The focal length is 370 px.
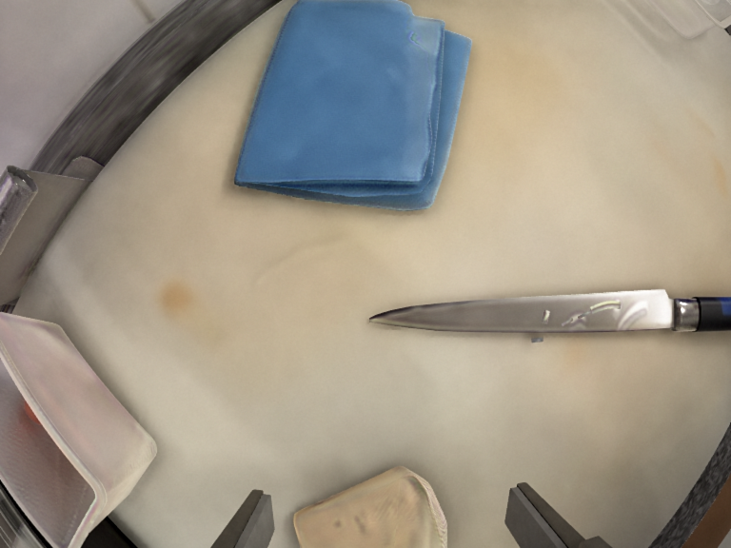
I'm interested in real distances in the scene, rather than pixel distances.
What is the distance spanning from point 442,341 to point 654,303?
147 millimetres

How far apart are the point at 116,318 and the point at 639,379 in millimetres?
339

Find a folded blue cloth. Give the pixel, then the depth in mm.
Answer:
(353, 105), 192 mm

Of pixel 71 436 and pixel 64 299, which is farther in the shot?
pixel 64 299

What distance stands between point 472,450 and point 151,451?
0.188m

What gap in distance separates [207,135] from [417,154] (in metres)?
0.132

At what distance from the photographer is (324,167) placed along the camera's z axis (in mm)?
187

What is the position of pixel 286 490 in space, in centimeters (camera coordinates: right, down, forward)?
(-4.5, 12.4, 18.3)

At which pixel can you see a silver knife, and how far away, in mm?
[697, 309], 179 mm

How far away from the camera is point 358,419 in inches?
7.39

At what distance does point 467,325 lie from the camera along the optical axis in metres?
0.189

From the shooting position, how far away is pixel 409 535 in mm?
144

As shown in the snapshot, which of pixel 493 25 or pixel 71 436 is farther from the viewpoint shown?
pixel 493 25

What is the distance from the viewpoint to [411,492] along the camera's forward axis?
0.160 metres

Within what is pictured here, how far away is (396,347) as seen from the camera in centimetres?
19.2

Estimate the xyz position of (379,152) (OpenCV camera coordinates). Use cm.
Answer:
(0.7, -6.4, 18.7)

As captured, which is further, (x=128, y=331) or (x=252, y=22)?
(x=252, y=22)

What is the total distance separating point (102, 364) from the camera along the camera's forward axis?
191 mm

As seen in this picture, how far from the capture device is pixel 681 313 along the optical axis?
179 mm
